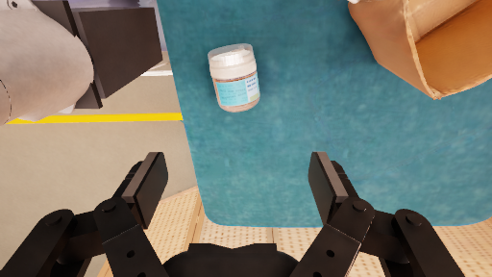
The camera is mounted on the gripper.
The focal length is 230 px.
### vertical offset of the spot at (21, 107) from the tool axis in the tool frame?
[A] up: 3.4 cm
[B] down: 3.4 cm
[B] down: 3.4 cm

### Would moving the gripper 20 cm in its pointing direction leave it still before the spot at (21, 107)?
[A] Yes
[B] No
[B] No

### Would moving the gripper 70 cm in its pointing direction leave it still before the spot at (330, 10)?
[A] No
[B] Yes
[A] No

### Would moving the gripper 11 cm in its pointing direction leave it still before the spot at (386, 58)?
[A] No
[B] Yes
[B] Yes

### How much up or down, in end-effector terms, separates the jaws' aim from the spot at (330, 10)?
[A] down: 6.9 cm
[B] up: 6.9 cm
[B] up: 6.9 cm

